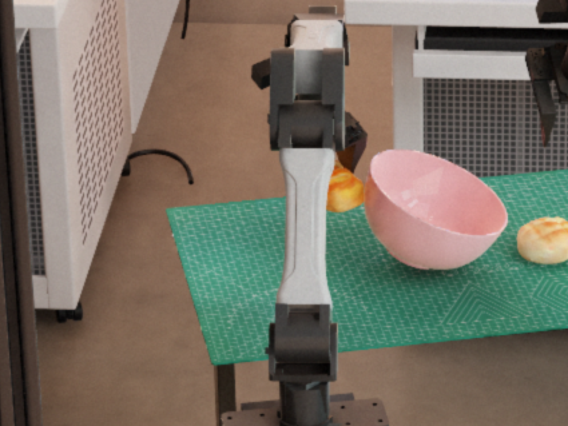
From the image, the width of the pink bowl is estimated at 0.2 m.
From where the picture was taken, the light brown bread @ <533, 245> is about 4.4 m away.
